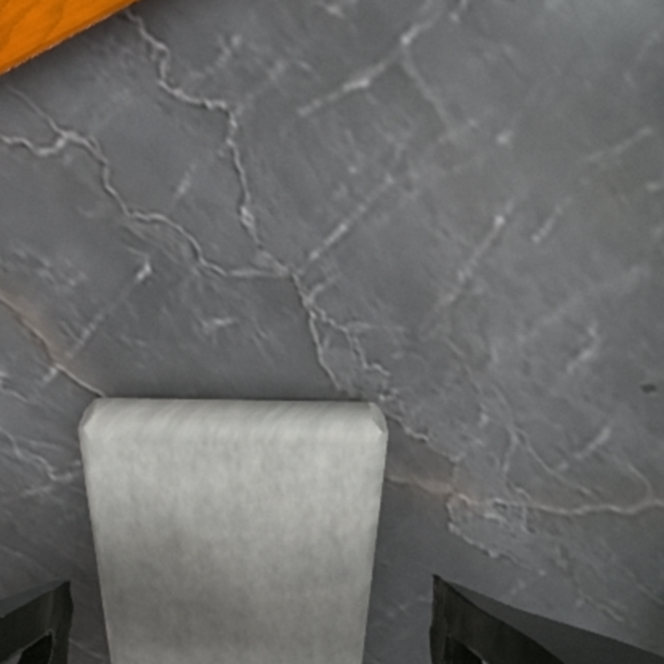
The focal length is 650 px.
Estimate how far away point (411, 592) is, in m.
0.19
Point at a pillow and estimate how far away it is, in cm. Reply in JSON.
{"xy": [249, 539], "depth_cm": 16.0}
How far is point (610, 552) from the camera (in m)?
0.18
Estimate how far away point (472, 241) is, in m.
0.14
